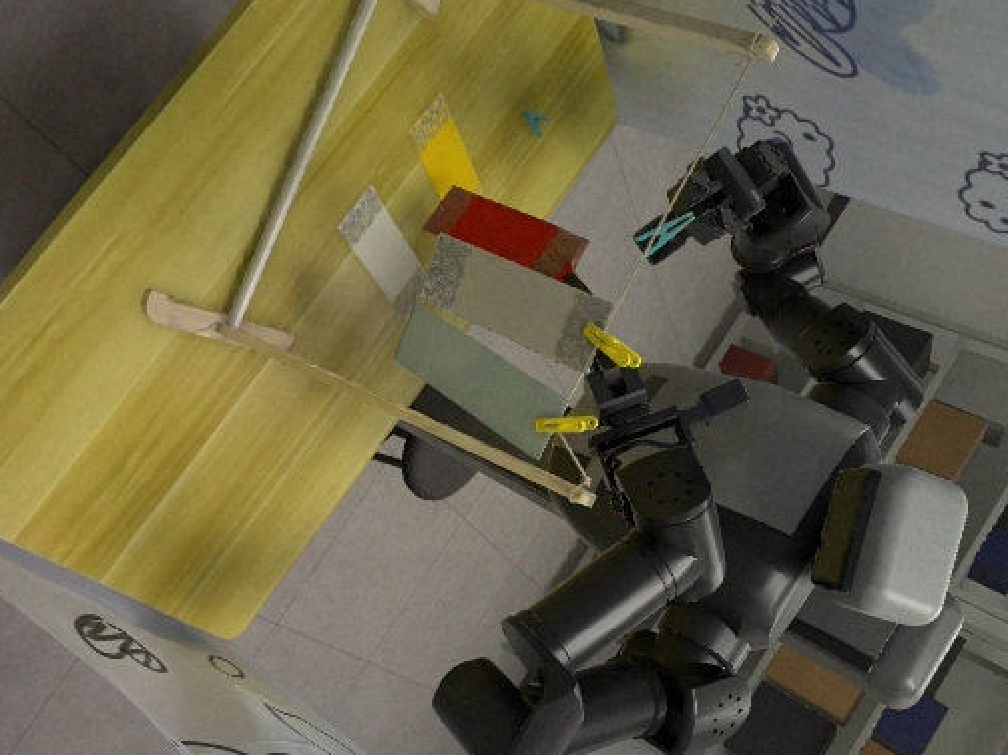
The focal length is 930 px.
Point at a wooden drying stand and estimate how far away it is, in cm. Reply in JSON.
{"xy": [168, 313], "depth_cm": 97.1}
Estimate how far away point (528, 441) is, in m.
0.90
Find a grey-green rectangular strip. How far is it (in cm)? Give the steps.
Location: (467, 371)
Opposite edges: (460, 406), (495, 352)
Apparent size = √((495 - 460)² + (406 - 352)²) = 64 px
Actual size ≈ 6.8 cm
Distance from the camera = focal length · actual size / apparent size = 930 · 6.8 / 64 = 98.8 cm
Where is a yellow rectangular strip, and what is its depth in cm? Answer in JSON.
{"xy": [449, 158], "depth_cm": 121.0}
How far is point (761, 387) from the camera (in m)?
1.12
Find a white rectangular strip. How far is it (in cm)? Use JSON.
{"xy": [407, 275], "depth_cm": 125.1}
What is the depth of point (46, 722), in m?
2.16
